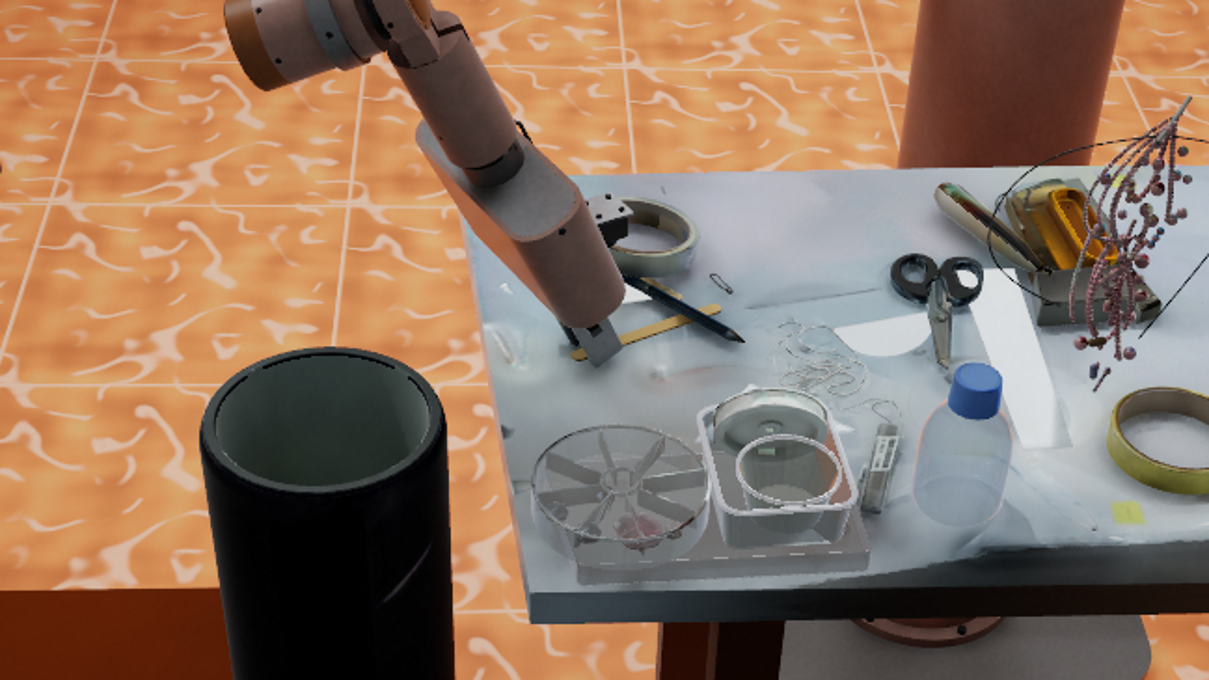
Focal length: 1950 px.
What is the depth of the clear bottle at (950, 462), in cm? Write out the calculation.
Real span ≈ 5.3 cm
Edge pixels: (916, 456), (1007, 474)
Apparent span = √((1007 - 916)² + (474 - 456)²) = 93 px
Depth = focal length × real span / apparent span = 1950 × 5.3 / 93 = 111.1 cm
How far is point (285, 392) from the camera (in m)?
1.183
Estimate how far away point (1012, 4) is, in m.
1.627
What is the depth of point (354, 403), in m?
1.200
